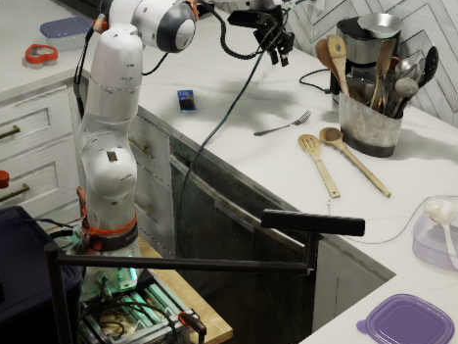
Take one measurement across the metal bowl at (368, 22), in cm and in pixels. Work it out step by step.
Physical size: about 12.5 cm
Edge pixels: (360, 25), (403, 25)
Apparent size = 403 - 360 = 43 px
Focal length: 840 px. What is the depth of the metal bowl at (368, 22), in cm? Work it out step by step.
Distance = focal length * physical size / apparent size = 840 * 12.5 / 43 = 244.2 cm
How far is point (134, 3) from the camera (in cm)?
177.9
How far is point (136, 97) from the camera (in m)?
1.816
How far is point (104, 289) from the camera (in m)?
1.950
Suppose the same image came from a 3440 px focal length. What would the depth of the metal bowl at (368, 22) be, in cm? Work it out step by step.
Distance = focal length * physical size / apparent size = 3440 * 12.5 / 43 = 1000.0 cm
